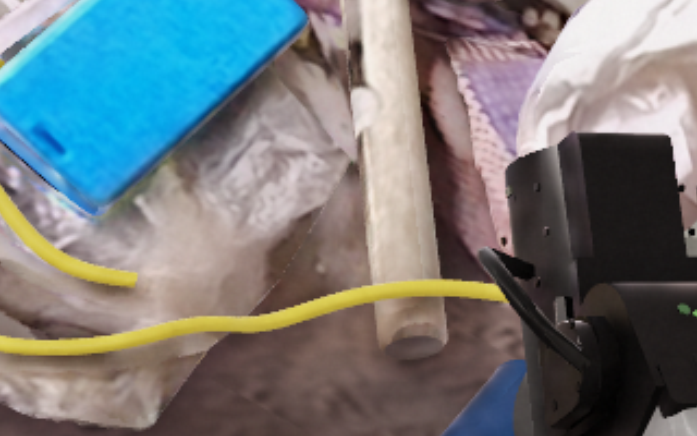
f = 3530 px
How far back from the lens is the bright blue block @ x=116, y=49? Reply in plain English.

Estimated at 1.53 meters.

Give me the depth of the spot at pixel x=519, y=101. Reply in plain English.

Depth: 1.59 meters.

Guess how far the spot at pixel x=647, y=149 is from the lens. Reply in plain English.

1.26 meters.

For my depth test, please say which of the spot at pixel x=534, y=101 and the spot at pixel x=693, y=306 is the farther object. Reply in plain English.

The spot at pixel x=534, y=101 sits farther back.

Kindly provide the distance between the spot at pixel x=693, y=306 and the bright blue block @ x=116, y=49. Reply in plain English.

My estimate is 0.42 meters.

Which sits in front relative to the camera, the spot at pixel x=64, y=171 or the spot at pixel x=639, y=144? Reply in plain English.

The spot at pixel x=639, y=144, by the look of it.

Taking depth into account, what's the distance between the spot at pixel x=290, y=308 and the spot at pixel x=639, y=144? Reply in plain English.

Close to 0.27 meters.

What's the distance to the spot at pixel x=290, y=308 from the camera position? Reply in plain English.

It's roughly 1.49 meters from the lens.

